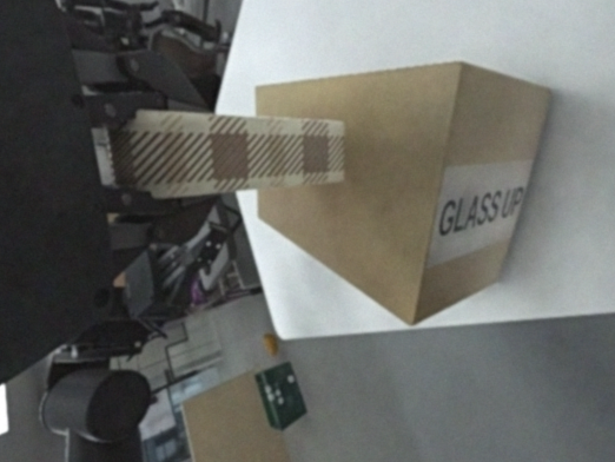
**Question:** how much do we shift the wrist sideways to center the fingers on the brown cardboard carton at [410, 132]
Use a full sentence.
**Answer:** The TCP must translate sideways to align with the brown cardboard carton at [410, 132], by 11.3 centimetres right.

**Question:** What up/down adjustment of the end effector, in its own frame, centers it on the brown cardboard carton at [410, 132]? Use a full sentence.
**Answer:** The TCP, moving up or down in the end effector's frame to center on the brown cardboard carton at [410, 132], needs to go 1.1 centimetres up.

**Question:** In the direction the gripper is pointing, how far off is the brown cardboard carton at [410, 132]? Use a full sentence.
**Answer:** The remaining forward travel before the fingers are even with the brown cardboard carton at [410, 132] is 1.5 centimetres.

